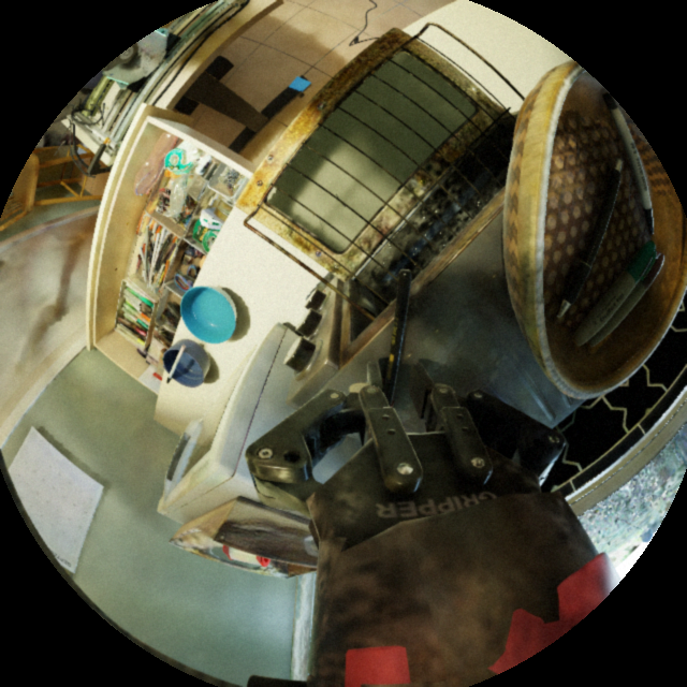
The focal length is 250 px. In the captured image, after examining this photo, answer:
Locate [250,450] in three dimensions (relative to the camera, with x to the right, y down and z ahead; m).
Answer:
(-0.033, 0.038, 0.079)

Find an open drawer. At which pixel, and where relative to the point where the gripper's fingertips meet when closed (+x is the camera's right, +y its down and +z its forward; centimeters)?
(110, 256), offset (-68.5, -26.6, 28.8)

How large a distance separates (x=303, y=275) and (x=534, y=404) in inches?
15.04

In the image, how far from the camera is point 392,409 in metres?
0.099

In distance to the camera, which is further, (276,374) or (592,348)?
(276,374)

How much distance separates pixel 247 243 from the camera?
0.375 metres

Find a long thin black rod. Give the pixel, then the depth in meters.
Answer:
[406,284], 0.144 meters

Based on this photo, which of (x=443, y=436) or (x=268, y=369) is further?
(x=268, y=369)

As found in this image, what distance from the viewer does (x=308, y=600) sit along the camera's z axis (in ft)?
1.752

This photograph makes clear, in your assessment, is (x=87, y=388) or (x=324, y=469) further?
(x=87, y=388)

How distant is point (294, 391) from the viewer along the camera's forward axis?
0.709 feet

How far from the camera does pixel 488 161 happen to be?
231 millimetres

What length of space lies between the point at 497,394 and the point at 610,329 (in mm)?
130

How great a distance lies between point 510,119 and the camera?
17.4cm

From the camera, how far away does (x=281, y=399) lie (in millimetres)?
320

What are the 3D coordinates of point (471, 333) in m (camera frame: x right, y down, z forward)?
(0.094, -0.007, 0.169)

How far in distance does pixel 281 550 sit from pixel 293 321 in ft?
1.204

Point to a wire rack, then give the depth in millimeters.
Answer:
(252, 229), 226 millimeters

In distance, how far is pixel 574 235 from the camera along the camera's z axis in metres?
0.114

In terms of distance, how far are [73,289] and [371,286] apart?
1.288m
